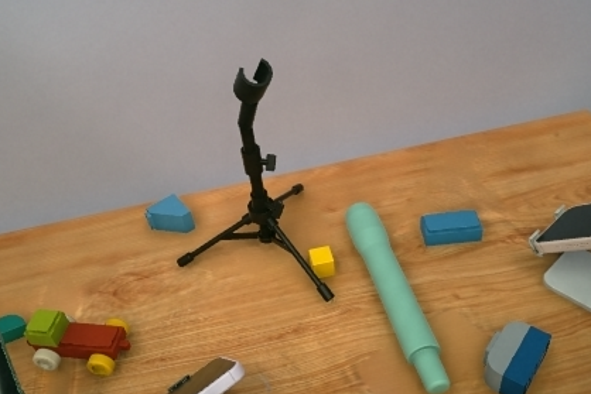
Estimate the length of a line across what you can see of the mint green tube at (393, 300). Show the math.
True size ~ 3.3 cm
Endpoints: (383, 305), (412, 292)
Size in pixels = sqrt((412 - 383)**2 + (305 - 292)**2) = 32 px
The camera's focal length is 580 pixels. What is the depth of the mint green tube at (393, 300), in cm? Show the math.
Depth = focal length * true size / size in pixels = 580 * 3.3 / 32 = 59.8 cm
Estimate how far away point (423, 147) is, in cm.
81.9
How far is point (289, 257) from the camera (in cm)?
70.3
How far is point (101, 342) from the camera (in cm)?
60.7
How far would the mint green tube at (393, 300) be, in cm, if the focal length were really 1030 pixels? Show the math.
Depth = focal length * true size / size in pixels = 1030 * 3.3 / 32 = 106.2 cm
